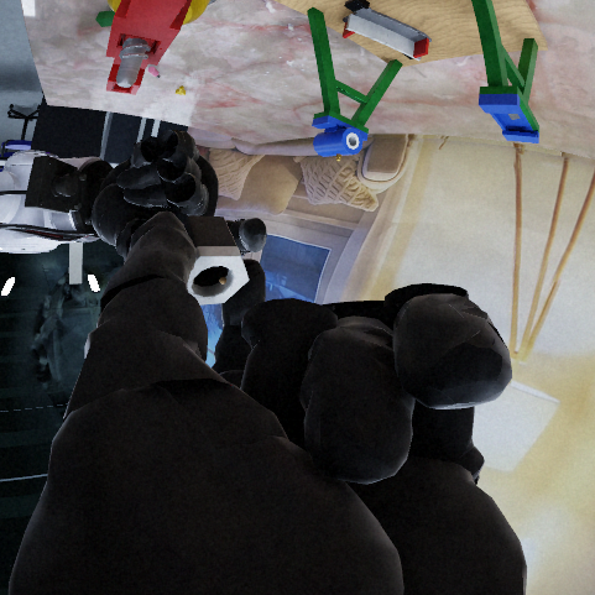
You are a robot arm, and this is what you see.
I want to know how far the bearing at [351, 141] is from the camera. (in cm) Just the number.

26.0

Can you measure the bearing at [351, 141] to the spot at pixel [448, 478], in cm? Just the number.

28.1

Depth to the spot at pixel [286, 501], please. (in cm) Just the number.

2.6

